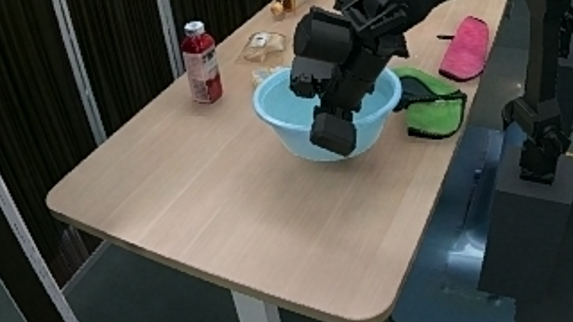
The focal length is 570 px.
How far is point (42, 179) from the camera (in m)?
1.463
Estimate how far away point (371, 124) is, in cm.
90.7
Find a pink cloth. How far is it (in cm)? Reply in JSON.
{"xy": [455, 68], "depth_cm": 126.9}
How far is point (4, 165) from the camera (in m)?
1.331
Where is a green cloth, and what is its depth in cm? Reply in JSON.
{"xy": [439, 99], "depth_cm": 116.0}
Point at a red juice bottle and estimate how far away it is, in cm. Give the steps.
Location: (206, 58)
Endpoints: (195, 35), (209, 103)
Size in the image = sqrt((209 - 195)^2 + (103 - 35)^2) = 69 px
Actual size ≈ 15.9 cm
Distance from the camera = focal length * actual size / size in the image = 570 * 15.9 / 69 = 131.3 cm
